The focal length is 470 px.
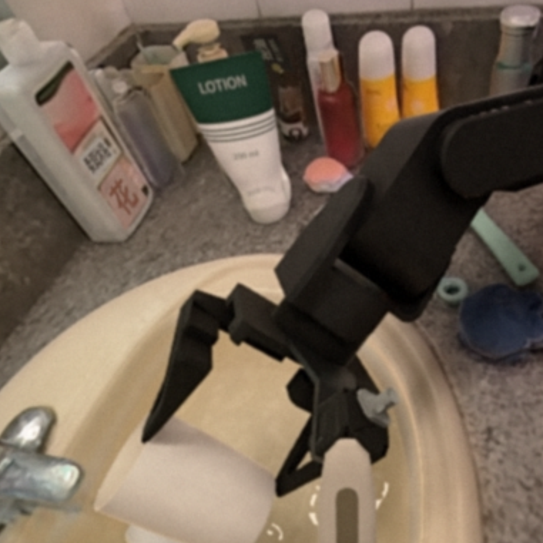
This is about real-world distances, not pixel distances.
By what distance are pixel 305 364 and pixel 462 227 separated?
0.387 feet

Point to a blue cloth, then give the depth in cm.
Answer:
(495, 327), 37.7 cm

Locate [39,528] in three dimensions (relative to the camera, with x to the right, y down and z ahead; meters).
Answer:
(-0.185, 0.211, 0.435)

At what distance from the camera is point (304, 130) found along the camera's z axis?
0.70 m

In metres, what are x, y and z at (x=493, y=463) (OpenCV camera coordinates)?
(0.175, 0.150, 0.344)

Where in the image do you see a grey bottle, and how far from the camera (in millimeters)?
(153, 146), 629 millimeters

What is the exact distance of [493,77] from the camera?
1.652 ft

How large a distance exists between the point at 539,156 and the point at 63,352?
0.47 meters

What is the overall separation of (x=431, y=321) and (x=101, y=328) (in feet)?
1.11

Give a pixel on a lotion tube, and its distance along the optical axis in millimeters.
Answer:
(218, 106), 480 millimeters

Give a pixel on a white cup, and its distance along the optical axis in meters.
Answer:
[197, 482], 0.294 meters

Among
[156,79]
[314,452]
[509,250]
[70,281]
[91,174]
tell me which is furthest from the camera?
[156,79]

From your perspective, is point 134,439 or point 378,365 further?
point 378,365

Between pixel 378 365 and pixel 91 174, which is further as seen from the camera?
pixel 91 174

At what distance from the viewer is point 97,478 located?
0.48m

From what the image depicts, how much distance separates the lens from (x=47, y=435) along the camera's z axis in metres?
0.45

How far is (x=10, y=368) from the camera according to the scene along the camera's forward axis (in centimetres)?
53.8

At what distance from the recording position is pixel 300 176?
62.9 cm

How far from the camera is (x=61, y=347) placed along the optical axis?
523 mm

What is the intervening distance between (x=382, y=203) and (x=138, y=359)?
14.16 inches

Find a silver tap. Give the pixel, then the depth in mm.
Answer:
(26,433), 447 mm

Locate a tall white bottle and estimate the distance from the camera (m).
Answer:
[110,204], 0.595 m

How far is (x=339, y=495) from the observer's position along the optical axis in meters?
0.09
